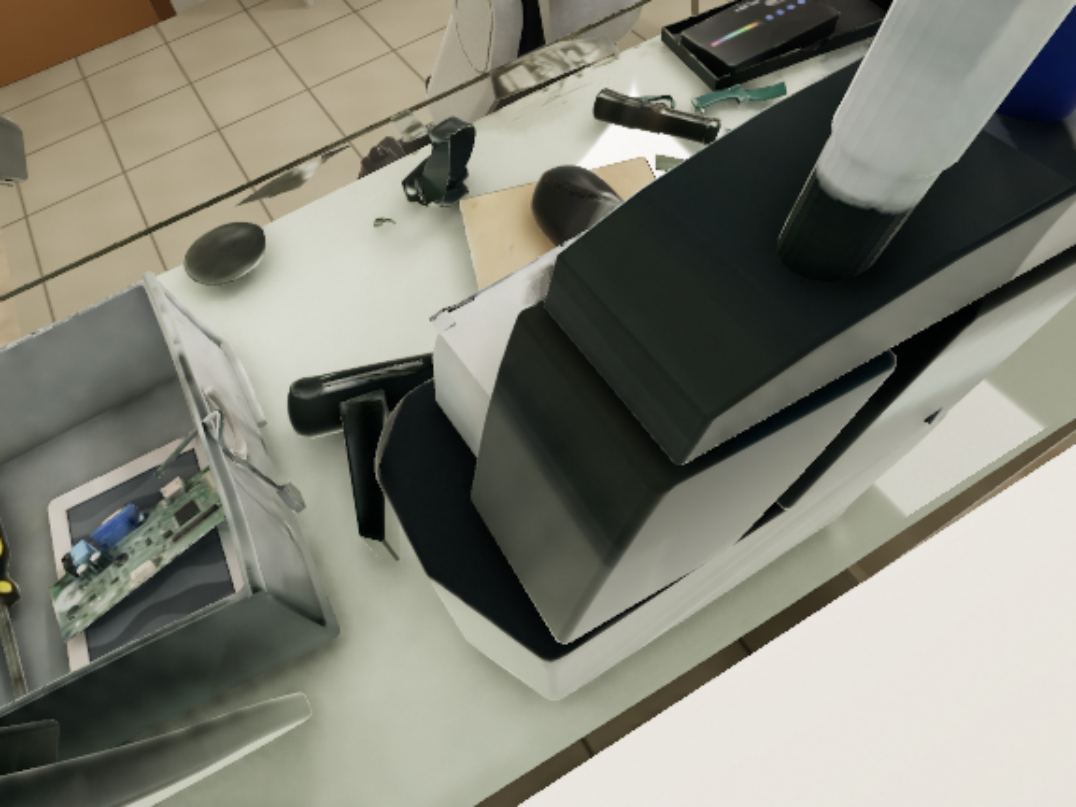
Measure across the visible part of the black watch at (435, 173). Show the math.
Real size ~ 6.5 cm
Edge pixels: (432, 205), (443, 119)
Size in the image = sqrt((443 - 432)**2 + (205 - 119)**2) = 87 px
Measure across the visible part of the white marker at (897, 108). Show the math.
Real size ~ 2.0 cm
Edge pixels: (855, 76), (961, 156)
Size in the image = sqrt((961 - 855)**2 + (156 - 76)**2) = 133 px
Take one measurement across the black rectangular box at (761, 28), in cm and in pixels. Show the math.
Real size ~ 12.6 cm
Edge pixels: (691, 54), (825, 5)
Size in the image = sqrt((825 - 691)**2 + (54 - 5)**2) = 143 px
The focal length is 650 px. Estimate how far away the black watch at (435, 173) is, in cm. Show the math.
Depth = focal length * real size / size in the image = 650 * 6.5 / 87 = 48.6 cm
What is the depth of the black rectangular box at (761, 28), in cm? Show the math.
Depth = focal length * real size / size in the image = 650 * 12.6 / 143 = 57.3 cm
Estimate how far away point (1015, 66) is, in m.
0.087
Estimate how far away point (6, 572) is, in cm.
40.8
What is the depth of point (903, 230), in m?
0.124
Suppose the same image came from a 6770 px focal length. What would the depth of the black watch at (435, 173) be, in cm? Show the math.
Depth = focal length * real size / size in the image = 6770 * 6.5 / 87 = 505.8 cm
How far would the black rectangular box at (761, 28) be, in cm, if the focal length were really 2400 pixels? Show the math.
Depth = focal length * real size / size in the image = 2400 * 12.6 / 143 = 211.5 cm
